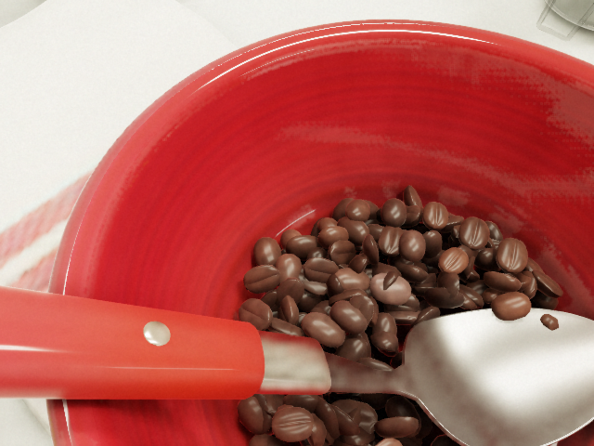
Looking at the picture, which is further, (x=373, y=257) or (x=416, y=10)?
(x=416, y=10)

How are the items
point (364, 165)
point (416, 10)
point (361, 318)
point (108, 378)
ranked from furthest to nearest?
1. point (416, 10)
2. point (364, 165)
3. point (361, 318)
4. point (108, 378)

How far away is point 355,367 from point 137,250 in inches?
2.16

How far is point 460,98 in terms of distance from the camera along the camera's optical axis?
15.4cm

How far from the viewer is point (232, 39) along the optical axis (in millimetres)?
234

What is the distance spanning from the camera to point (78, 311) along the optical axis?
3.05 inches

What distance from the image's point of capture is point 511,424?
12.7 centimetres

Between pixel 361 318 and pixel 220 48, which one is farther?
pixel 220 48

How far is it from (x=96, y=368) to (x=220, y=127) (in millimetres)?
74

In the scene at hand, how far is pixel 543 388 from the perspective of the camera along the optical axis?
134 millimetres

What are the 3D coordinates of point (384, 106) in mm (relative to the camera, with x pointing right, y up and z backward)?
(27, 36, -156)

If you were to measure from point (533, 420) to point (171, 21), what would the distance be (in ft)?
0.63

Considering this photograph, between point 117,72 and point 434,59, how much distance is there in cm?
11.7

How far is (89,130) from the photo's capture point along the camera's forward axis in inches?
6.95

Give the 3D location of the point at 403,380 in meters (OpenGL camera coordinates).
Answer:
(0.026, -0.038, -0.122)

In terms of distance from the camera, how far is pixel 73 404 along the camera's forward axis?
0.08 meters

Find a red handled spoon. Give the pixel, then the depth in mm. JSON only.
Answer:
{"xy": [515, 376], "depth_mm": 137}

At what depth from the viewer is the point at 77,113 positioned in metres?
0.18
